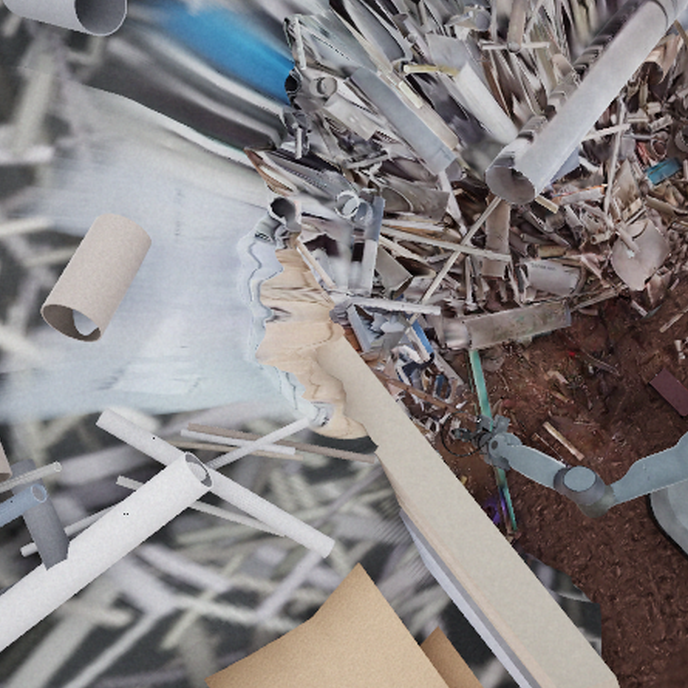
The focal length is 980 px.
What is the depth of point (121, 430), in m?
2.446
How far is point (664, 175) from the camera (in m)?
3.562
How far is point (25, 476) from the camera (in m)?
2.418
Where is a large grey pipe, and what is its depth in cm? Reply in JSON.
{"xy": [546, 136], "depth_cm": 305.4}
